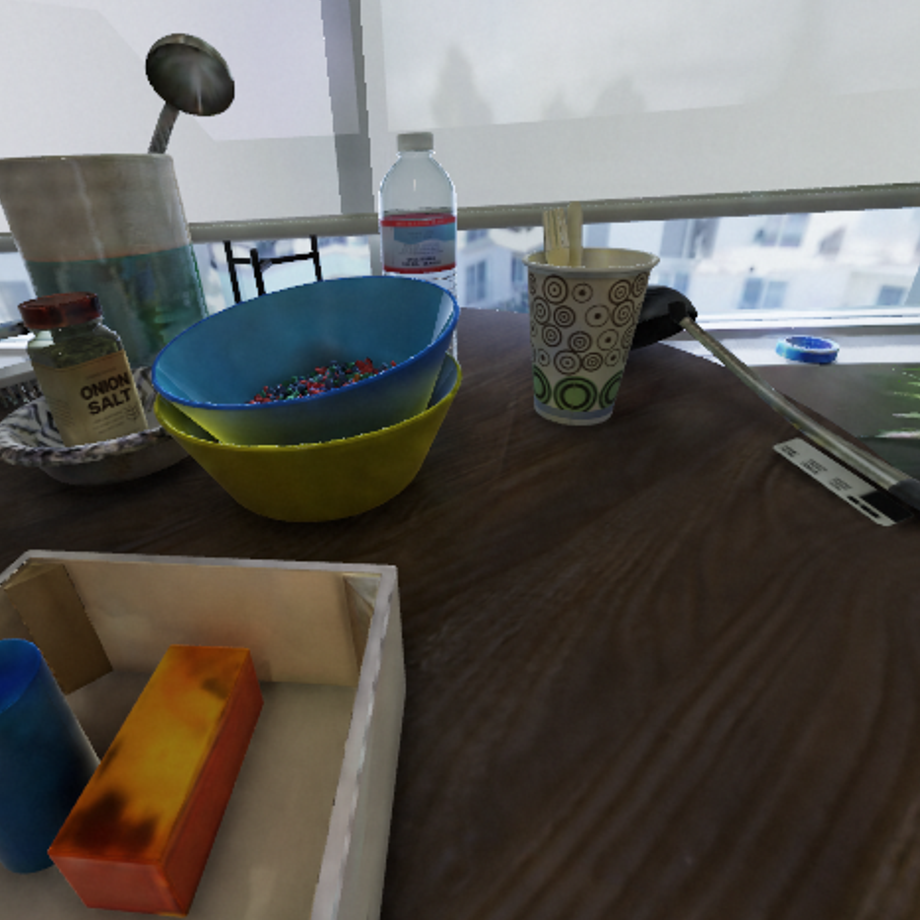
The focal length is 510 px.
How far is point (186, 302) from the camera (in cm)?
43.5
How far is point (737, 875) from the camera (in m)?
0.138
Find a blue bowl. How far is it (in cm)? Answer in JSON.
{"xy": [261, 339], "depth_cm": 35.6}
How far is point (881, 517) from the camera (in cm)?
26.4
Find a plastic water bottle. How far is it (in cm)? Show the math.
Position in the image: (418, 197)
Edges: (380, 224), (457, 224)
Size in the image = 457 - 380 = 77 px
True size ≈ 6.1 cm
Depth = focal length · true size / size in the image = 510 · 6.1 / 77 = 40.4 cm
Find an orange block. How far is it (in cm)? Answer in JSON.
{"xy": [107, 855], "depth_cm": 11.9}
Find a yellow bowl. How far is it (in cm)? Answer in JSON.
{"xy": [359, 479], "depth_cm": 25.3}
